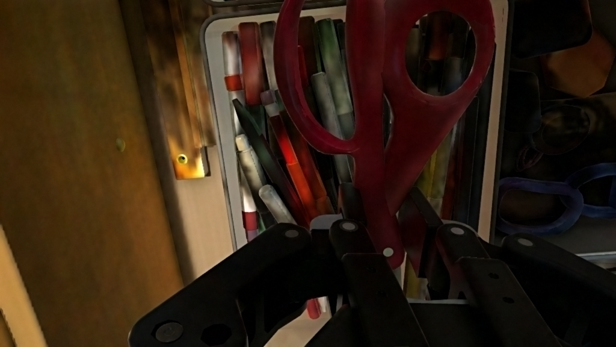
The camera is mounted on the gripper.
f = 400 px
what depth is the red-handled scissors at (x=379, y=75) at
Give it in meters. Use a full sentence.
The estimated depth of the red-handled scissors at (x=379, y=75) from the camera is 0.142 metres.
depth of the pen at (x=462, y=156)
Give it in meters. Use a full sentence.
The image puts the pen at (x=462, y=156) at a depth of 0.217 metres.
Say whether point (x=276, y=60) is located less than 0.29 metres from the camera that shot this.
Yes
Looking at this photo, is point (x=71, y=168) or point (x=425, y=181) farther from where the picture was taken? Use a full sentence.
Out of point (x=71, y=168) and point (x=425, y=181), the one further from the camera is point (x=425, y=181).
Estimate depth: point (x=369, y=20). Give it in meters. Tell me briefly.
The scene depth at point (x=369, y=20) is 0.136 metres.
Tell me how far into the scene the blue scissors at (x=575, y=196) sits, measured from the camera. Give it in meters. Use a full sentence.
Looking through the camera, the blue scissors at (x=575, y=196) are about 0.247 metres away.
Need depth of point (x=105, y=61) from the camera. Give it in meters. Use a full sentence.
In this image, the depth of point (x=105, y=61) is roughly 0.218 metres.
